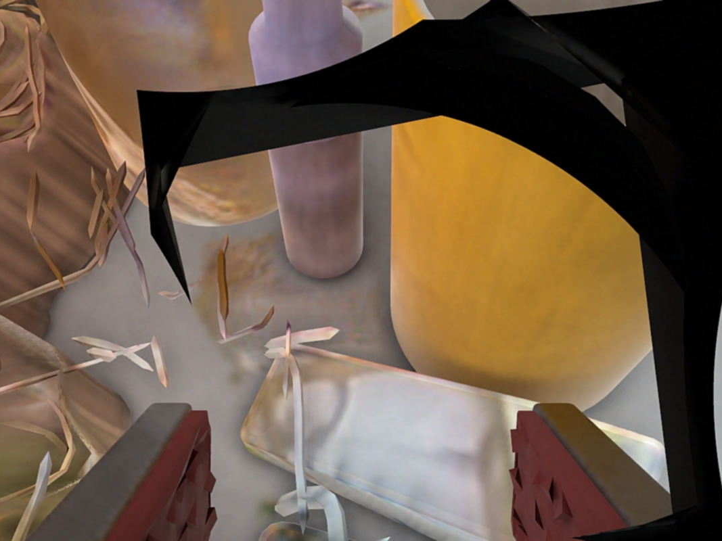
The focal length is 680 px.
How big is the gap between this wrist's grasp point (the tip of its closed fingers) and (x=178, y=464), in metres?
0.026

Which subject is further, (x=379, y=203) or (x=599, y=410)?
(x=379, y=203)

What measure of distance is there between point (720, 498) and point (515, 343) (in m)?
0.137

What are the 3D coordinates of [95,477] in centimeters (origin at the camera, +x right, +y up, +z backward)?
(-2.5, -2.0, -6.4)

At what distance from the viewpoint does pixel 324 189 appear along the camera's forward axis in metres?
0.179

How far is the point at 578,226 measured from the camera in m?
0.108

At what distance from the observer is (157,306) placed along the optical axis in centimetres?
21.6

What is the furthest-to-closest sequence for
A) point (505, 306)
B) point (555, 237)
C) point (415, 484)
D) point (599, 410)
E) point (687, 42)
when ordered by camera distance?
point (599, 410)
point (415, 484)
point (505, 306)
point (555, 237)
point (687, 42)

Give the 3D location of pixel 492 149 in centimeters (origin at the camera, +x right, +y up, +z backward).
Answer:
(2.0, 1.9, -10.4)

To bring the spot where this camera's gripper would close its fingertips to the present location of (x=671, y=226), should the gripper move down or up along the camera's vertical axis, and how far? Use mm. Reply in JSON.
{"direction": "up", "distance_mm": 27}

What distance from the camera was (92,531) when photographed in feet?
0.177

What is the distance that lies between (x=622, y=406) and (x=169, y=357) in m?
0.136

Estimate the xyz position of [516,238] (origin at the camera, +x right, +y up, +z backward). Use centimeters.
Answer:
(2.7, 0.6, -11.7)

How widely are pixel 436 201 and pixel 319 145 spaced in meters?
0.050

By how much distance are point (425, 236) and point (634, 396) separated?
0.326 feet

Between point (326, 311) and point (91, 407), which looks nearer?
point (91, 407)

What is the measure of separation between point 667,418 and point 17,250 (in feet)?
0.701

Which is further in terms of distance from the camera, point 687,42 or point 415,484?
point 415,484

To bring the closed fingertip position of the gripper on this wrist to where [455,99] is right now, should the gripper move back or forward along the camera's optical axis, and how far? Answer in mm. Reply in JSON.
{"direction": "back", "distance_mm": 69}

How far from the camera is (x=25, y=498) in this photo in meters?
0.146

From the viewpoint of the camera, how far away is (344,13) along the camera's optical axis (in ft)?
0.491

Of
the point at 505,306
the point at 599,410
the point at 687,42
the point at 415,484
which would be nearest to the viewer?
the point at 687,42

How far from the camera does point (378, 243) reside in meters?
0.228

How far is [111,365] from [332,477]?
0.081 m

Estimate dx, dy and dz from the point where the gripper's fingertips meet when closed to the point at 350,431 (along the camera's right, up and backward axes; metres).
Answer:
(-0.003, -0.015, -0.085)

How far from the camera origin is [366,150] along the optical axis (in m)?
0.250

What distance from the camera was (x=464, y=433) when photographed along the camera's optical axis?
159 mm
